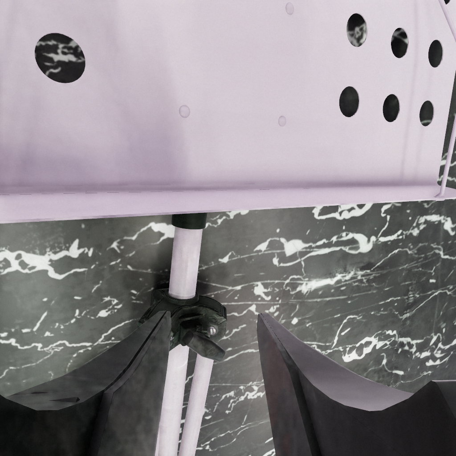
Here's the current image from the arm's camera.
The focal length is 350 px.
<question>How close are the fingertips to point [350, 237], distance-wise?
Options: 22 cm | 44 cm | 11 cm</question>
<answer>22 cm</answer>
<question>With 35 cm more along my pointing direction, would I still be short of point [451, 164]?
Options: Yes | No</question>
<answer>No</answer>
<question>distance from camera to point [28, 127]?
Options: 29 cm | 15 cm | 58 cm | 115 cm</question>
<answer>15 cm</answer>
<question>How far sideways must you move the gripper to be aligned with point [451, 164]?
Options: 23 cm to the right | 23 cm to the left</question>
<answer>23 cm to the right</answer>
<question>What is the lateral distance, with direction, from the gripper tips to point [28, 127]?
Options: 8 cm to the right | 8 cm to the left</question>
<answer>8 cm to the left</answer>
